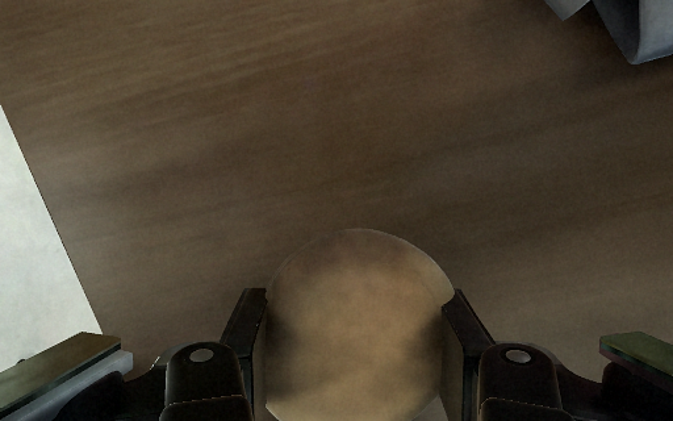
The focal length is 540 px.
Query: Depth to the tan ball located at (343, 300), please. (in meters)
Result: around 0.116 m
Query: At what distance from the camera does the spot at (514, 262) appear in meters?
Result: around 0.179 m
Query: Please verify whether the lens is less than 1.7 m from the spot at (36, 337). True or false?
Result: true
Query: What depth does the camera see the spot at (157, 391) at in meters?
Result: around 0.092 m
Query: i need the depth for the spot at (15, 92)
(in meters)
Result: around 0.163 m
